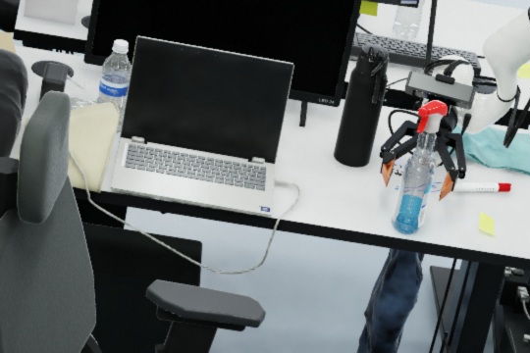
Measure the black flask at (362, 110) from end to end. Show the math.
Physical span ≈ 26.3 cm
Endpoints: (350, 166), (377, 45)
Span in pixels = sqrt((377 - 350)^2 + (166 - 45)^2) = 124 px
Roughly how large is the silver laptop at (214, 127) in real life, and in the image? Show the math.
Physical span ≈ 32.0 cm
Endpoints: (123, 112), (279, 139)
Span in pixels = sqrt((279 - 123)^2 + (139 - 112)^2) = 158 px
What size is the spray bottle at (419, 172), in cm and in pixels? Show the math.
Physical span ≈ 20.8 cm
Endpoints: (404, 234), (429, 133)
Span in pixels = sqrt((429 - 404)^2 + (234 - 133)^2) = 104 px
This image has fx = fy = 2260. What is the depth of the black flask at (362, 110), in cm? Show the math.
Depth = focal length * physical span / span in pixels = 2260 * 26.3 / 124 = 479.3 cm
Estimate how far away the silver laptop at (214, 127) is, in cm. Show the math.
Depth = focal length * physical span / span in pixels = 2260 * 32.0 / 158 = 457.7 cm
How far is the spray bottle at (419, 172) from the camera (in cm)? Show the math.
Depth = focal length * physical span / span in pixels = 2260 * 20.8 / 104 = 452.0 cm
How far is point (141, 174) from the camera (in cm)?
444.8
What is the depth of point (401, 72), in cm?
515.5
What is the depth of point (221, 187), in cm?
446.0
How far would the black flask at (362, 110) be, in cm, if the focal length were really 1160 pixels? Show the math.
Depth = focal length * physical span / span in pixels = 1160 * 26.3 / 124 = 246.0 cm
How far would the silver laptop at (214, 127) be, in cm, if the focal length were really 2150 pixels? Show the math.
Depth = focal length * physical span / span in pixels = 2150 * 32.0 / 158 = 435.4 cm
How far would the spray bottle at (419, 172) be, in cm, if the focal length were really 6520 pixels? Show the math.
Depth = focal length * physical span / span in pixels = 6520 * 20.8 / 104 = 1304.0 cm
